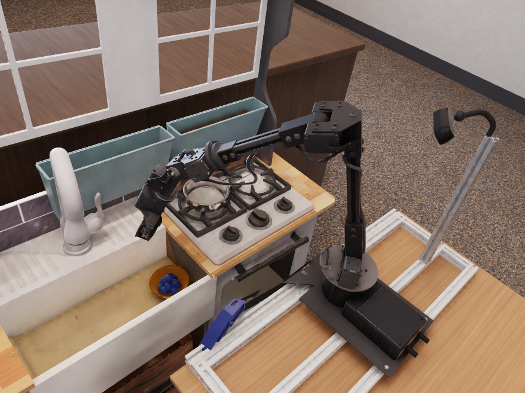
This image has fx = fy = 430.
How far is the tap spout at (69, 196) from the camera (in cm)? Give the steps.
Physical size ≈ 15.3 cm
Endpoints: (60, 147), (78, 245)
Size in the image = √((78 - 60)² + (245 - 147)²) = 100 px
Distance from the camera = focal length · physical size / size in the image = 430 · 15.3 / 100 = 65.8 cm
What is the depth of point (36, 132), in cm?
71.1
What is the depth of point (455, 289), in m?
0.884
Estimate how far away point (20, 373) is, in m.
0.637
